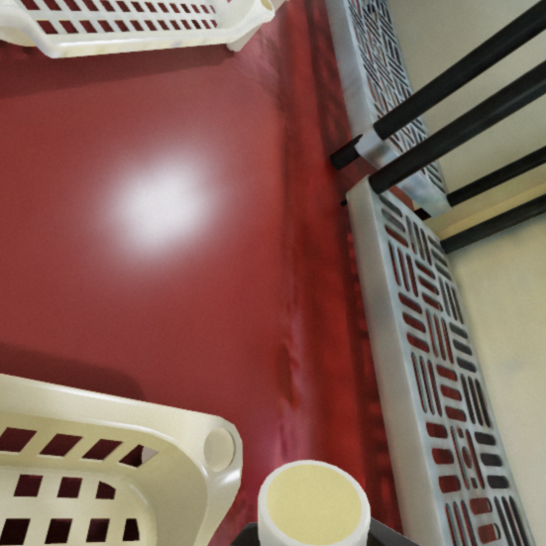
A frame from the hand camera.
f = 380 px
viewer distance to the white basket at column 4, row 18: 16.6 centimeters
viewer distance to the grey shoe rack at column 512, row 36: 34.6 centimeters
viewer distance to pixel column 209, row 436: 16.9 centimeters
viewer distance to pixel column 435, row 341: 39.7 centimeters
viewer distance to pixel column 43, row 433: 12.3 centimeters
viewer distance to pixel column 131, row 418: 13.5 centimeters
